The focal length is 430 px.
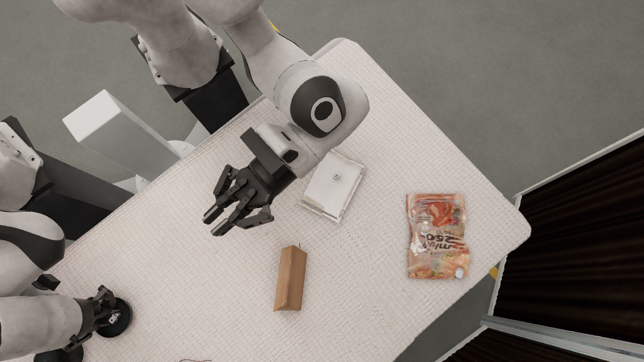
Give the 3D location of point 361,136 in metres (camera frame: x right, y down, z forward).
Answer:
(0.090, -0.103, 0.976)

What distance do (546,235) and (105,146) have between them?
121.9cm

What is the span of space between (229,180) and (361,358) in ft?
1.465

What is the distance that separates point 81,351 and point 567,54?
1.931 meters

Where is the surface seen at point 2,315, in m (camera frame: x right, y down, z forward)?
(-0.424, 0.179, 0.565)

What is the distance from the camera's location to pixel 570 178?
1.195 meters

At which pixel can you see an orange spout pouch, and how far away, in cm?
(433, 214), 91.2 cm

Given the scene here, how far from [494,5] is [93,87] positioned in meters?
1.728

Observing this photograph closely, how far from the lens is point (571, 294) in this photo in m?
0.996

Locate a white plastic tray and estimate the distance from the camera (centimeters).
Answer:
[334, 200], 93.7 centimeters

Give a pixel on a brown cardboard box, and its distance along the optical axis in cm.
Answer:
(291, 253), 82.7 cm

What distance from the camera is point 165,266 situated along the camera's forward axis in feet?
3.031

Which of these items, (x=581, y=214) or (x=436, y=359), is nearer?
(x=581, y=214)

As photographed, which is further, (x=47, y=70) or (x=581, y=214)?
(x=47, y=70)

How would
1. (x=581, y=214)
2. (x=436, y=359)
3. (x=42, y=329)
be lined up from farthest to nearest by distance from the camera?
(x=436, y=359) → (x=581, y=214) → (x=42, y=329)

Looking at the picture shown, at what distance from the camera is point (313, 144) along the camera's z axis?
0.701 m

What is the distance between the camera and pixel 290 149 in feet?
2.178

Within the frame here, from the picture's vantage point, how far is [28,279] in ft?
2.098

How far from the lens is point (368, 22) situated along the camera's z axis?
5.947 feet

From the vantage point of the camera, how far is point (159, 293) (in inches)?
35.86
